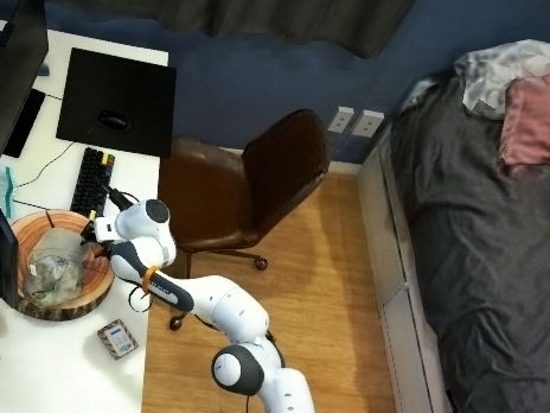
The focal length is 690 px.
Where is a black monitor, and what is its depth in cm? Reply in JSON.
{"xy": [0, 116], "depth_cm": 208.0}
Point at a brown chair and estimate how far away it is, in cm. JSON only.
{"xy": [279, 175], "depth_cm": 264.0}
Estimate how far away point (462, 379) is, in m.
2.403
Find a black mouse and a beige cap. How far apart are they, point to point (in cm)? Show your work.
Black mouse: pixel (116, 122), depth ≈ 240.3 cm
Beige cap: pixel (58, 286), depth ≈ 191.3 cm
Gap across the image ≈ 52.7 cm
Depth gap = 240.3 − 191.3 = 49.0 cm
Distance = √(gap across the image² + depth gap²) = √(52.7² + 49.0²) = 72.0 cm
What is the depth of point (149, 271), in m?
1.653
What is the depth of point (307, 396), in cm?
149.7
